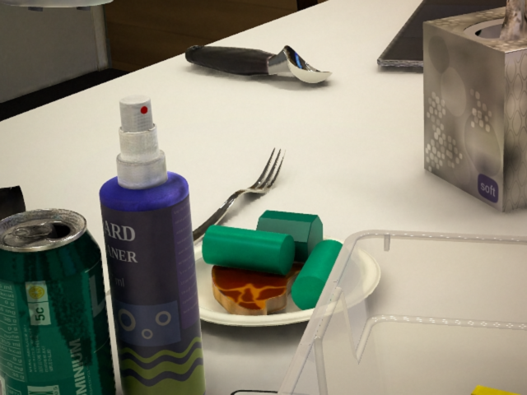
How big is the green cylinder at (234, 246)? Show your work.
True span ≈ 6.5 cm
Edges: (202, 242), (294, 255)
Apparent span = sqrt((294 - 202)^2 + (255 - 242)^2) = 93 px
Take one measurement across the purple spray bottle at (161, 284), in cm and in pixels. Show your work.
True span ≈ 4.9 cm
Edges: (110, 289), (196, 282)
Apparent span = sqrt((196 - 110)^2 + (289 - 282)^2) = 86 px
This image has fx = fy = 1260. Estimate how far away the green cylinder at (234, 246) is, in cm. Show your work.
Distance = focal length * true span / apparent span = 1260 * 6.5 / 93 = 88.1 cm
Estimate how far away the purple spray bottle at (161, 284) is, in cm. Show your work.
Distance = focal length * true span / apparent span = 1260 * 4.9 / 86 = 71.8 cm
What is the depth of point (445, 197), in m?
1.030
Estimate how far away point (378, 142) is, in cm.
115.9
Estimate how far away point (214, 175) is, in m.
1.104
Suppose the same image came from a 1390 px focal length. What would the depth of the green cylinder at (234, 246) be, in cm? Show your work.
Distance = focal length * true span / apparent span = 1390 * 6.5 / 93 = 97.2 cm
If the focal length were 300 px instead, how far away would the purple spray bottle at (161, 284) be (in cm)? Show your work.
Distance = focal length * true span / apparent span = 300 * 4.9 / 86 = 17.1 cm
